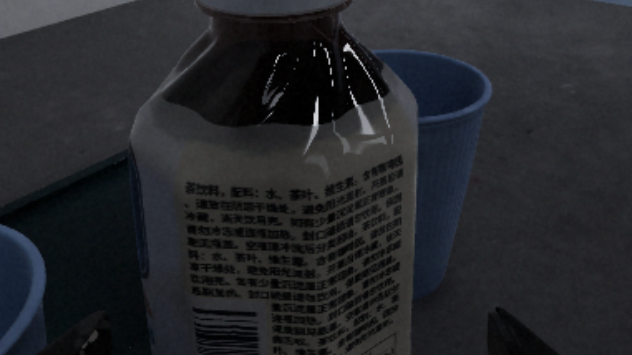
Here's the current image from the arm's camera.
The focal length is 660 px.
**Question:** How much does the wrist need to advance for the fingertips to be even with pixel (x=133, y=329) (meters)? Return JSON.
**Answer:** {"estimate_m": 0.132}

**Question:** How far are the tips of the gripper jaws from pixel (x=596, y=252) (meters)? Return JSON.
**Answer:** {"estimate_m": 0.266}

**Question:** From the jaws, how far left or right is pixel (x=133, y=329) (meters)? Return JSON. Positive means right.
**Answer:** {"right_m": -0.083}

